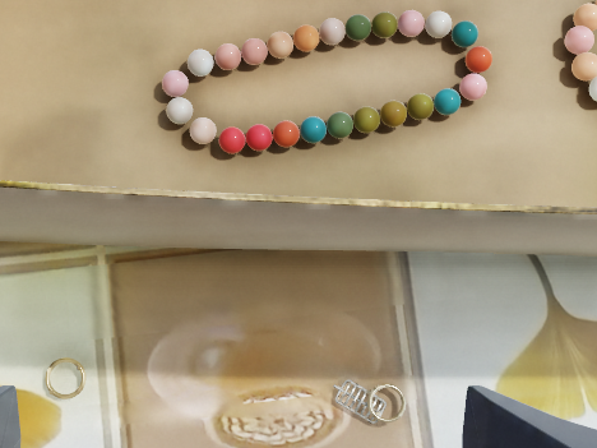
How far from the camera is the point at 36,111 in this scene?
13.32 inches

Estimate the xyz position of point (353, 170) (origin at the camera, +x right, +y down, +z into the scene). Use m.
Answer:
(0.019, -0.019, 0.340)

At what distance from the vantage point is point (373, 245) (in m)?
0.32

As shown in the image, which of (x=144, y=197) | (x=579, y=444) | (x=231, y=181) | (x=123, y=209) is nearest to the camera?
(x=579, y=444)

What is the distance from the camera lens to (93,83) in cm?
34.1

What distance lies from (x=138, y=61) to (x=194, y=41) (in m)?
0.02

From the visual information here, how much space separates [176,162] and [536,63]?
0.13 meters

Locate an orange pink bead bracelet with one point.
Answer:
(593, 15)

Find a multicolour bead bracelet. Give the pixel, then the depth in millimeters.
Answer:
[259,52], 337 millimeters

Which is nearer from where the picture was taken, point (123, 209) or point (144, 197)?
point (144, 197)

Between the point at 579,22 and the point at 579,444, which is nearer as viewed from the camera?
the point at 579,444

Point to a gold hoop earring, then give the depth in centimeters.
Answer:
(83, 375), 32.3 centimeters

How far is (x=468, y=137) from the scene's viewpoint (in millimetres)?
344

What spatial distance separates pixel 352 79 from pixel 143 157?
0.261 ft

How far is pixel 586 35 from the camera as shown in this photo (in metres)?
0.34

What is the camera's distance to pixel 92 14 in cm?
34.5

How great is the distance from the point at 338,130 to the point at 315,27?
1.65 inches

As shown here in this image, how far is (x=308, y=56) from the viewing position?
34.6cm

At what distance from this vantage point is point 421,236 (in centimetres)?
28.7

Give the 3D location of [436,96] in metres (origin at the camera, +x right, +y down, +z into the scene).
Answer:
(0.048, -0.044, 0.339)
